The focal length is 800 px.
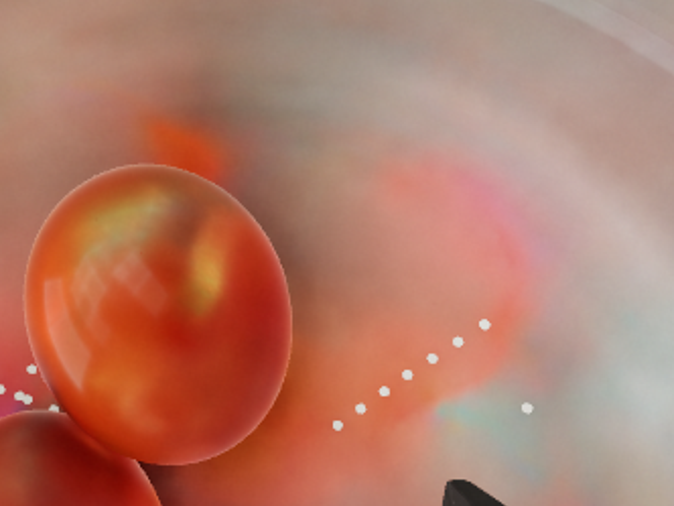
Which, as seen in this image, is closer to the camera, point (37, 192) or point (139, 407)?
point (139, 407)

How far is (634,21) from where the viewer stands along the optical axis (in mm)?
120

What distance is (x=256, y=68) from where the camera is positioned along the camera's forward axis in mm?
171

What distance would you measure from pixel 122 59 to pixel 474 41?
0.071 metres

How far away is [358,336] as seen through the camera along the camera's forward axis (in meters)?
0.199

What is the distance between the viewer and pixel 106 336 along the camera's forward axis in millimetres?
138

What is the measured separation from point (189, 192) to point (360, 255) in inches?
2.29

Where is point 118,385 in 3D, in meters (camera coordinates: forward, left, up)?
(0.142, 0.040, -0.024)

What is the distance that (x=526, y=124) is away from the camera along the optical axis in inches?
6.51

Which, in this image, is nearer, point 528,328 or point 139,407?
point 139,407

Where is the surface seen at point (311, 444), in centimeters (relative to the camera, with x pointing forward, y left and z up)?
(19.9, 0.7, -4.6)

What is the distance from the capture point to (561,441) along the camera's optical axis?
19.4 centimetres

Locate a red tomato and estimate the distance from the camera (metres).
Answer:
[193, 368], 0.144 metres

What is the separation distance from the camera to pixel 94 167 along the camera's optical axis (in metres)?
0.185

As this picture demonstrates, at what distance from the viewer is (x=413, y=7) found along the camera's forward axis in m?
0.140

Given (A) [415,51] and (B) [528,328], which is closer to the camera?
(A) [415,51]

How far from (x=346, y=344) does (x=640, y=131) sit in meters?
0.084

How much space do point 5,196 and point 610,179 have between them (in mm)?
130
